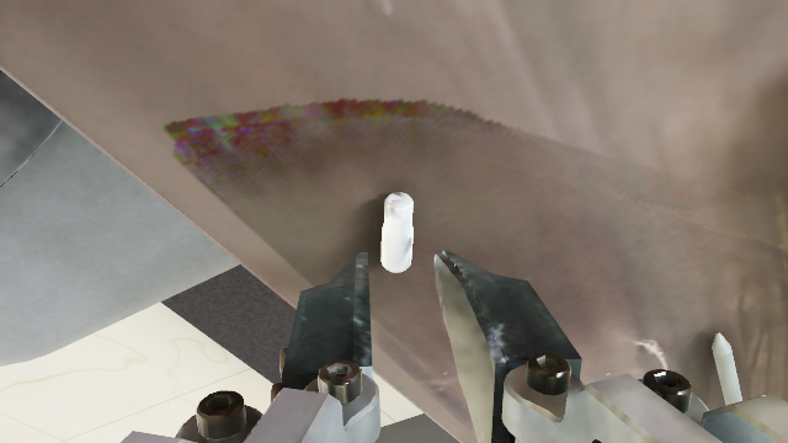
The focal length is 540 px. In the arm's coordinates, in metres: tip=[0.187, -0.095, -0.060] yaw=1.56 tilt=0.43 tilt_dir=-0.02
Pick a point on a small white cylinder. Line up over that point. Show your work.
Small white cylinder: at (390, 234)
Where the gripper would land: (399, 244)
Gap right in the picture ≈ -0.002 m
Gap up in the picture ≈ 0.003 m
Picture right, in the arm's axes = (cos(yaw), sin(yaw)) = (cos(1.56), sin(1.56)) = (0.011, 1.000)
Picture up, in the arm's axes = (-sin(yaw), cos(yaw)) = (-1.000, 0.011)
Move = gap right · picture right + gap up · picture up = -0.002 · (0.011, 1.000) + 0.003 · (-1.000, 0.011) = (-0.003, -0.002) m
Goal = tip + move = (0.187, -0.095) + (-0.003, -0.002) = (0.184, -0.097) m
Distance to move = √((-0.003)² + (-0.002)²) = 0.004 m
Lined up before the move (within 0.02 m)? 0.004 < 0.02, so yes
